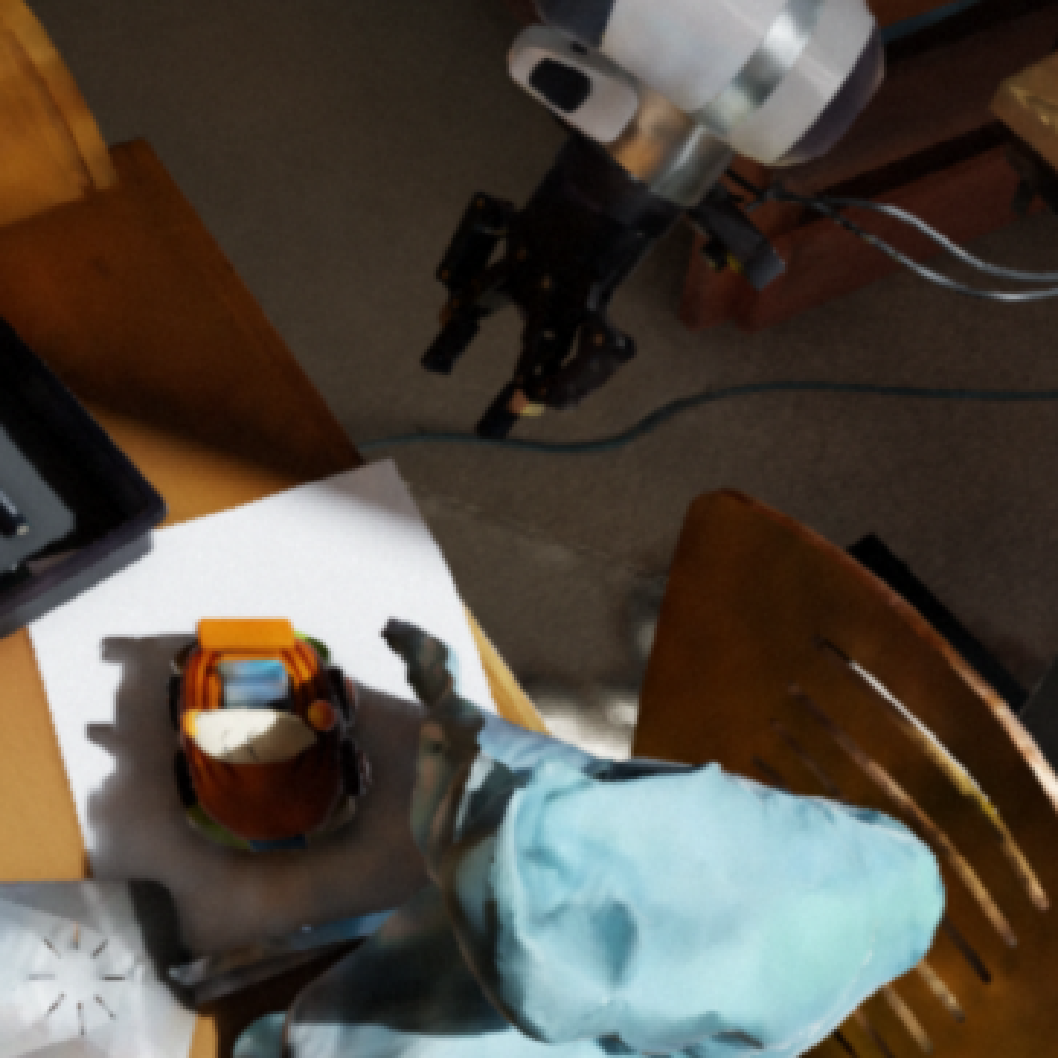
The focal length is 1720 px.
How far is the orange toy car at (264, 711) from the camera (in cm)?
86.0
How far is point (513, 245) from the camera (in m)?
1.002
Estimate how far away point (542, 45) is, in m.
0.912
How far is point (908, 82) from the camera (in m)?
1.835
